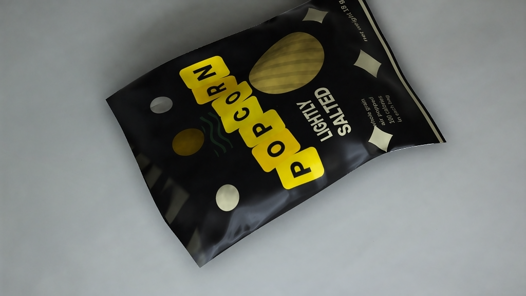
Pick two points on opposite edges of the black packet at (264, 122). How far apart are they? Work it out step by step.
Actual span ~ 16.7 cm
Edges: (146, 183), (394, 56)
Span in pixels = sqrt((394 - 146)**2 + (183 - 56)**2) = 279 px
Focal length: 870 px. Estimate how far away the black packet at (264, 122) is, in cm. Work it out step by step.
Distance from the camera = focal length * actual span / span in pixels = 870 * 16.7 / 279 = 52.1 cm
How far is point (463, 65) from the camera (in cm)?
53.3
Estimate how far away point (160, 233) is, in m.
0.515
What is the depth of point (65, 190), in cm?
52.6
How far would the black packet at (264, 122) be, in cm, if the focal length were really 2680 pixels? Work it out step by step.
Distance from the camera = focal length * actual span / span in pixels = 2680 * 16.7 / 279 = 160.4 cm
